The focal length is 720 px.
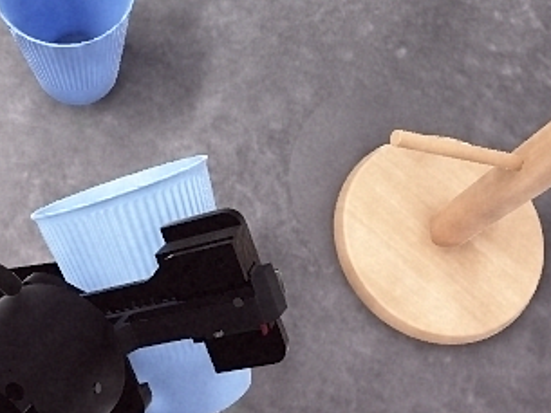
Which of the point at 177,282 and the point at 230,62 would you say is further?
the point at 230,62

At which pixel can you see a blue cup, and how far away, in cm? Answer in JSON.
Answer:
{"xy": [64, 4], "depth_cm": 50.0}

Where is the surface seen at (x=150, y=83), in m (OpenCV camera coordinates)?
(-0.094, -0.092, 0.538)

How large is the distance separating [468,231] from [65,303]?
317 mm

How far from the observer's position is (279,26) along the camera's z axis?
0.576 metres

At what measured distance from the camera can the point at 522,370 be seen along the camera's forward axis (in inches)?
20.51

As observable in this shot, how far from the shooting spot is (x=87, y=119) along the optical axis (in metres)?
0.519

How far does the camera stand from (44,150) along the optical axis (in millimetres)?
505

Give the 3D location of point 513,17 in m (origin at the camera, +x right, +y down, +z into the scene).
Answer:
(0.201, -0.161, 0.624)

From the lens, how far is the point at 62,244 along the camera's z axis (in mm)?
306

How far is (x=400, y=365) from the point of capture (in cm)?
50.5

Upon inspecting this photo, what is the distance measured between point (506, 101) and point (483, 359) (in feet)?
0.691

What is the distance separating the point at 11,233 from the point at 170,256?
0.274 m

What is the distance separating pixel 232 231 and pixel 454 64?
40.4 cm

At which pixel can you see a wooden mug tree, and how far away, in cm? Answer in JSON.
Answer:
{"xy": [441, 219], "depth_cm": 50.6}

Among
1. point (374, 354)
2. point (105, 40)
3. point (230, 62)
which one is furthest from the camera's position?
point (230, 62)

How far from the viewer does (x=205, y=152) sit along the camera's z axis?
1.733 feet

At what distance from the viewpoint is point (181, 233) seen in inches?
10.19
